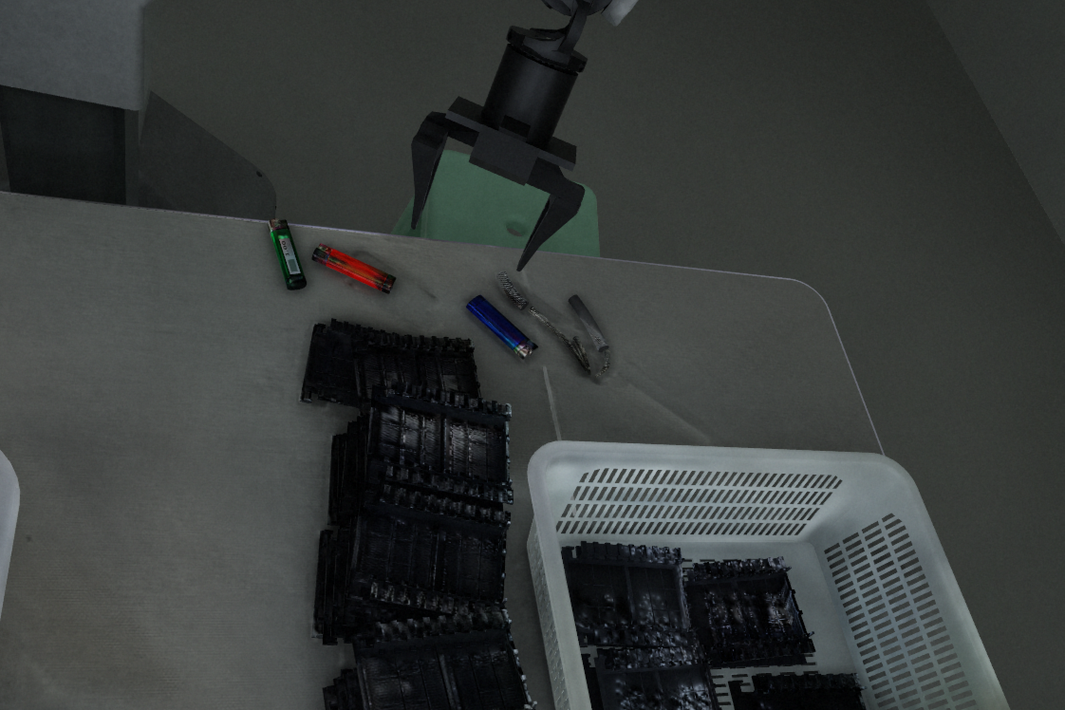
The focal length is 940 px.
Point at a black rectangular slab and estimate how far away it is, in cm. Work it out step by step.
Location: (730, 617)
Edge pixels: (743, 561), (755, 659)
Size in pixels = sqrt((755 - 743)^2 + (659 - 561)^2) = 99 px
Real size ≈ 9.3 cm
Depth = focal length * real size / size in pixels = 940 * 9.3 / 99 = 88.3 cm
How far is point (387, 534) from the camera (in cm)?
71.8
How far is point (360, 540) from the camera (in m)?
0.709
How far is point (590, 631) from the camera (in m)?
0.793
